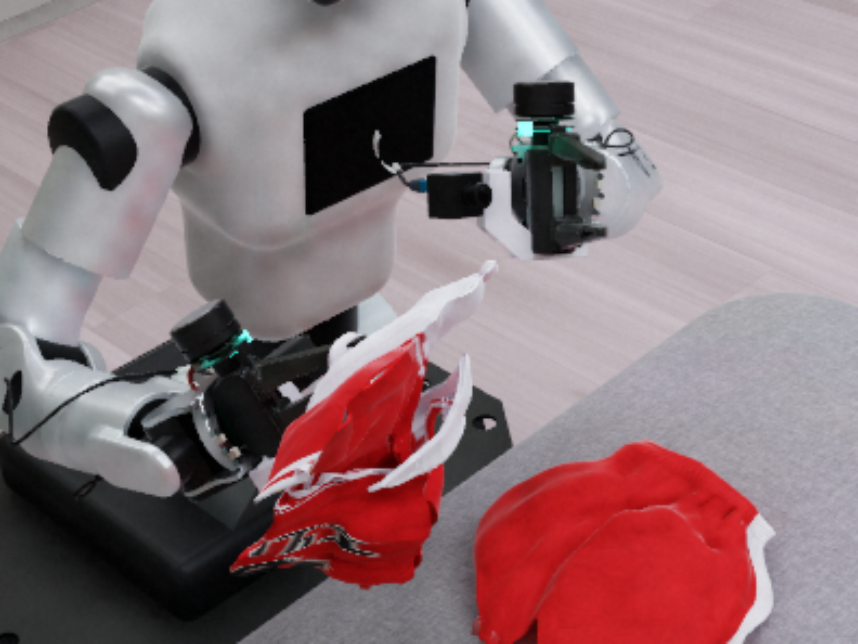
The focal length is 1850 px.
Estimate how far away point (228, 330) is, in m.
1.227
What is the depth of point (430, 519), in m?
1.214
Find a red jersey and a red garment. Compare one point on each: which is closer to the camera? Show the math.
Red jersey: at (334, 493), depth ≈ 117.1 cm
Red garment: at (679, 560), depth ≈ 142.2 cm
Comparison: 117.1 < 142.2
Closer: red jersey
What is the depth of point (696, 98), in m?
2.974
